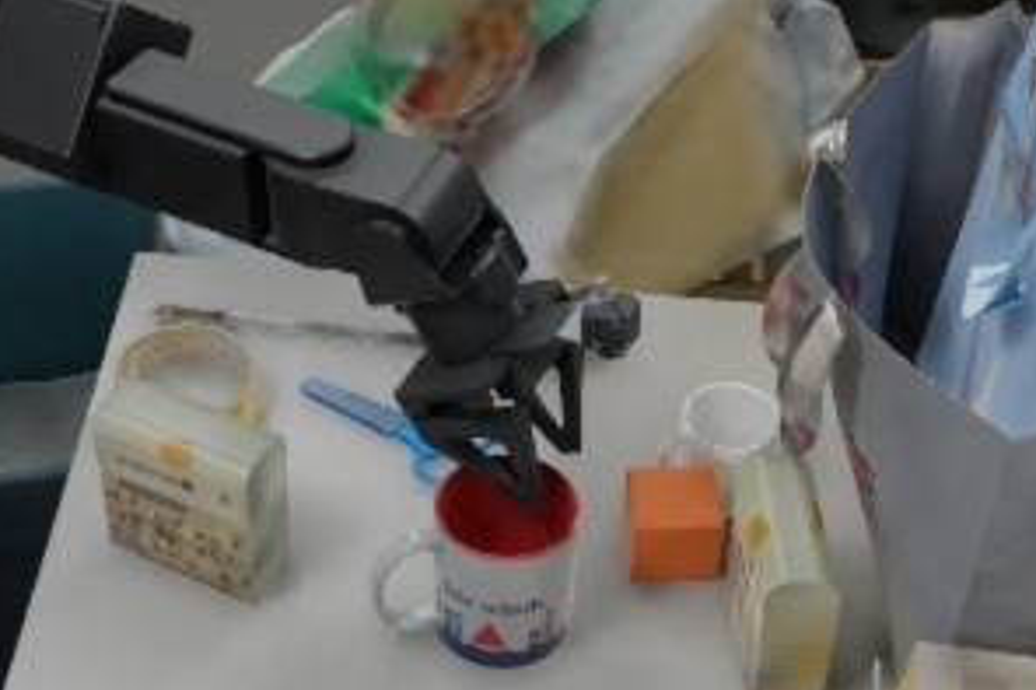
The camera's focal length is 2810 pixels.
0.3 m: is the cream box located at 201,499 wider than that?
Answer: No.
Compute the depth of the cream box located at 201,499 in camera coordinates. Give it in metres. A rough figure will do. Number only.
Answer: 1.6
